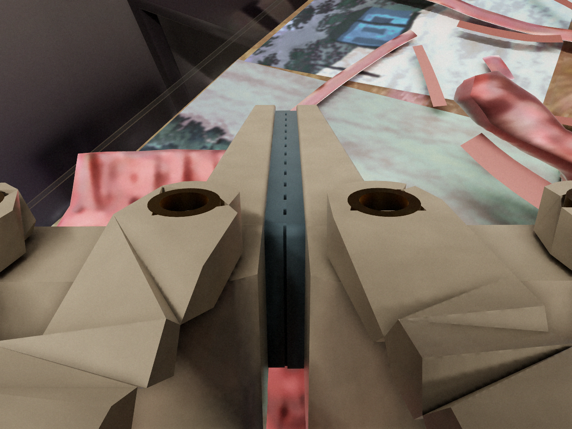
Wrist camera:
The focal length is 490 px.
what in-plane offset gets the end effector aligned with the pink strip at (467, 9) in the wrist cam view
Tell me briefly.
Jog 88mm to the right and 22mm up.
My fingers vs point (474, 118): how far apart, left to right? Tell me briefly.
53mm to the right, approximately.
How far to go forward till I'm level with the pink strip at (467, 9)? Tell me briefly.
Something like 165mm.
After going 30mm forward, am I still short of point (114, 171)?
Yep
Need the left-right offset of point (114, 171) wrt the fingertips. Tell me briefly.
Best guess: 59mm to the left.
From this vantage point, how far off is point (474, 118)? Tell me briefly.
Point (474, 118) sits about 138mm away.
